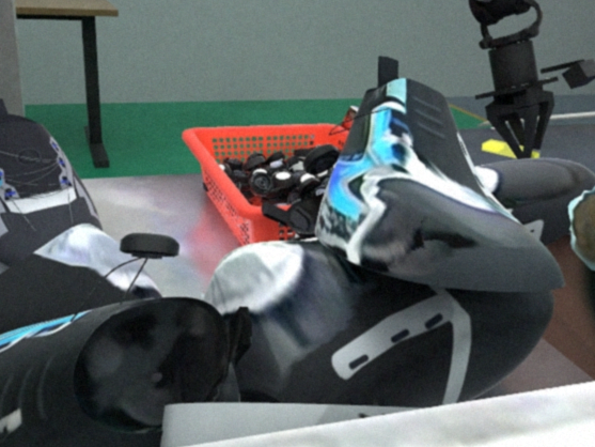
Please tell me the depth of point column 419, row 155 as seen from the camera. Round it.
Answer:
Approx. 0.41 m
Determine the distance from the yellow block at column 492, row 148 to point column 92, row 371. Round it.
Answer:
Approx. 0.74 m
the red plastic basket at column 199, row 145 or the yellow block at column 492, row 148 nearer to camera
Answer:
The red plastic basket
Compute the depth of point column 92, row 371 in camera coordinates. Round it.
Answer:
Approx. 0.30 m
